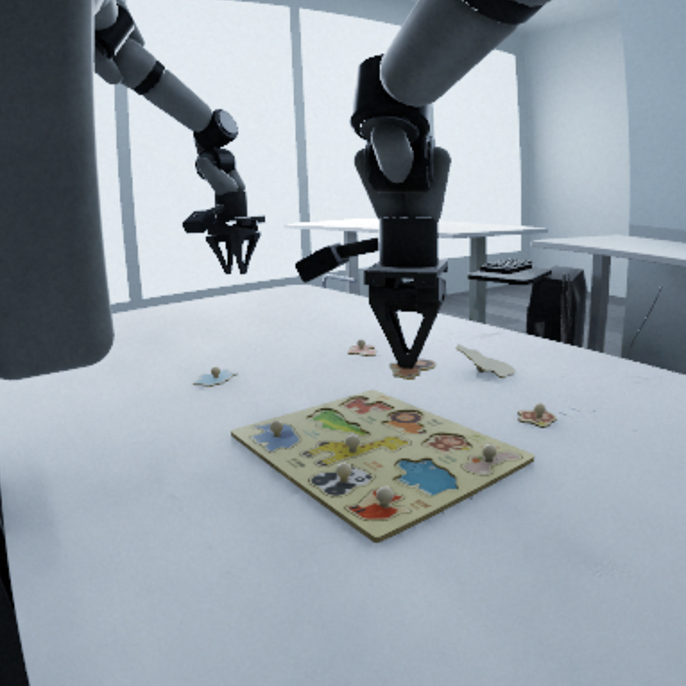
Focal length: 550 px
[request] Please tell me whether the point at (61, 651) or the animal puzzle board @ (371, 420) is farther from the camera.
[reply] the animal puzzle board @ (371, 420)
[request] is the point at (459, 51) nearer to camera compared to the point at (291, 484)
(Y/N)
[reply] Y
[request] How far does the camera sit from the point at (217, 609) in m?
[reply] roughly 0.285 m
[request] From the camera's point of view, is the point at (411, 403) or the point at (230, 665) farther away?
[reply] the point at (411, 403)
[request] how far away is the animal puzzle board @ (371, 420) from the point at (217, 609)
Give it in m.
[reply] roughly 0.282 m
